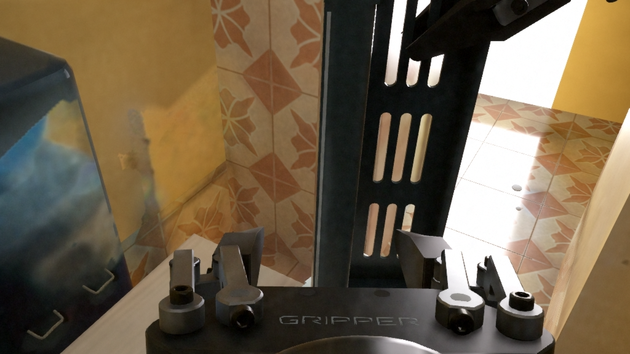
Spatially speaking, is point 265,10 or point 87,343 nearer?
point 87,343

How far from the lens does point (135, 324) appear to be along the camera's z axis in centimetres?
56.6

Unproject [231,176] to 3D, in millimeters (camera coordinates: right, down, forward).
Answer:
(-258, -3, 1610)

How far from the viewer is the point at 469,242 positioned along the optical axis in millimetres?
1747

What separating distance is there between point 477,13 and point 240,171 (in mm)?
1406

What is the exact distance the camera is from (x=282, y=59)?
127.1 centimetres

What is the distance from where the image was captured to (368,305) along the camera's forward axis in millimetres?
132

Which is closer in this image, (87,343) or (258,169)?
(87,343)

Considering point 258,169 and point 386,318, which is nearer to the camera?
point 386,318

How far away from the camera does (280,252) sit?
1.69 meters

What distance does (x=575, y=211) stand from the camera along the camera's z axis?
1888 millimetres

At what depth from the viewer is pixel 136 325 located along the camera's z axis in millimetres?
566

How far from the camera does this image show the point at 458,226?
1.81 meters

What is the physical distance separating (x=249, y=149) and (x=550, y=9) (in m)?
1.34

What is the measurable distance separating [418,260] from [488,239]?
66.12 inches

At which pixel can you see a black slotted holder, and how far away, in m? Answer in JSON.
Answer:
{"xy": [340, 124], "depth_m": 0.172}

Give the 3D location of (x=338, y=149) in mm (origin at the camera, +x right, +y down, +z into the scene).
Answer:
(8, -10, 178)

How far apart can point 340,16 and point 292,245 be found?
1.51 metres
